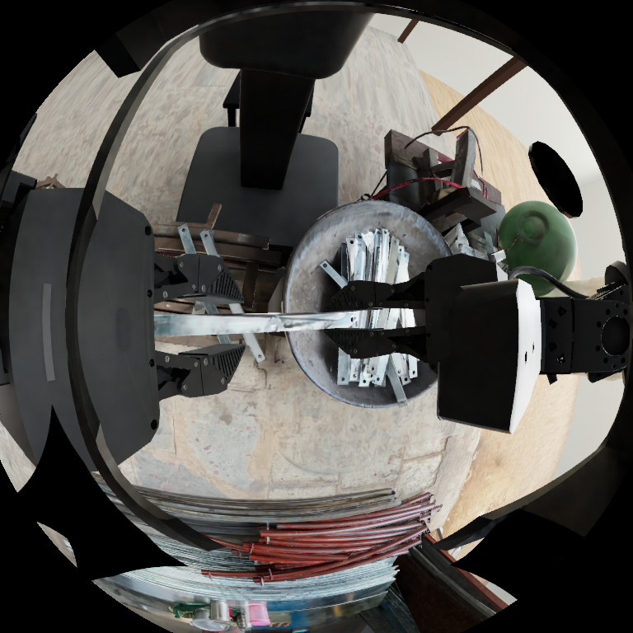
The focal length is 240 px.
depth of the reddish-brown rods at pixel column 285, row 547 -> ~854 mm
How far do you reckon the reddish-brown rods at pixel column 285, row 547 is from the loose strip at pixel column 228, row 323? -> ~1400 mm
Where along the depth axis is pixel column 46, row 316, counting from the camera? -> ~29 mm
